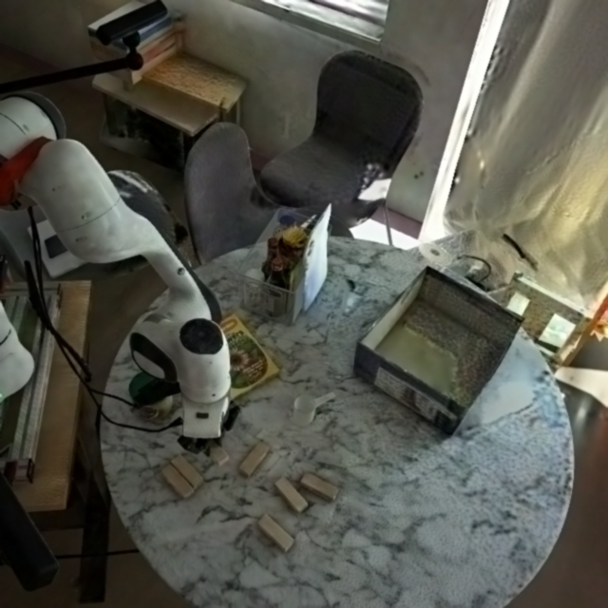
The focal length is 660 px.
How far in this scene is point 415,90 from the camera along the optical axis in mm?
2274

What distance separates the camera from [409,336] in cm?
159.2

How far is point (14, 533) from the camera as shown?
64.9 centimetres

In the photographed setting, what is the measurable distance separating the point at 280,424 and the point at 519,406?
545 millimetres

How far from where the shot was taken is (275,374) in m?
1.488

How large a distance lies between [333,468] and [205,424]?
1.214ft

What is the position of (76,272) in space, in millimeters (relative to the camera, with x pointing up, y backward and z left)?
(99, -2032, 704)

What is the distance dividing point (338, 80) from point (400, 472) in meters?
1.565

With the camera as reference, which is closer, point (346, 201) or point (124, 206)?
point (124, 206)

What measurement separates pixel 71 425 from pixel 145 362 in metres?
0.431

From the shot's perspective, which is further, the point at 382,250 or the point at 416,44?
the point at 416,44

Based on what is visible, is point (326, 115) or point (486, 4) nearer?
point (486, 4)

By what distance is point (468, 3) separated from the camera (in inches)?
83.30

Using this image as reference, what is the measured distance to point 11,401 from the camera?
56.52 inches

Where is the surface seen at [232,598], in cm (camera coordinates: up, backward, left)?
(-53.2, -118.4, 12.9)

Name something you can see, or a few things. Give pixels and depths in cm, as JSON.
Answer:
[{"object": "wooden furniture", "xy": [216, 92], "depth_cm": 271.4}, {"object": "wooden block", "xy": [299, 503], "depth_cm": 129.1}, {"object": "chair", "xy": [349, 150], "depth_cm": 249.4}, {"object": "dark blue open box", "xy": [458, 340], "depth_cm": 159.5}]

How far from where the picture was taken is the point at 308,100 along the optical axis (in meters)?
2.706

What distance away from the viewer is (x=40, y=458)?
1356 mm
